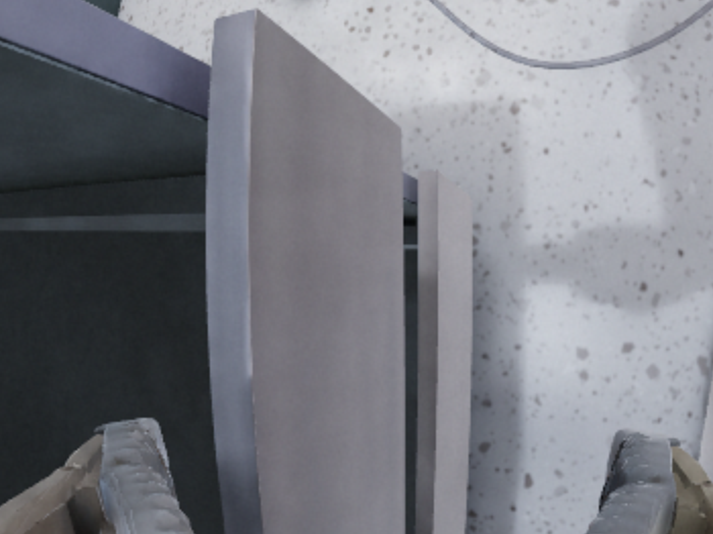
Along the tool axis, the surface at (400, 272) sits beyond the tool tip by 123 mm.
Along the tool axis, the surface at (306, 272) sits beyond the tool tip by 36 mm.
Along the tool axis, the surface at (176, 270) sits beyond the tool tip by 210 mm.
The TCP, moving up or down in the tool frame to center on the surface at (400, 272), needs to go 39 mm up.
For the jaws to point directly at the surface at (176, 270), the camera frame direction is up.
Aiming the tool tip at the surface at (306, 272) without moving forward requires 25 mm left and 47 mm up.
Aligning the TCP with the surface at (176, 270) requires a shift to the left.
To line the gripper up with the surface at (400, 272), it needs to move 7 mm right.
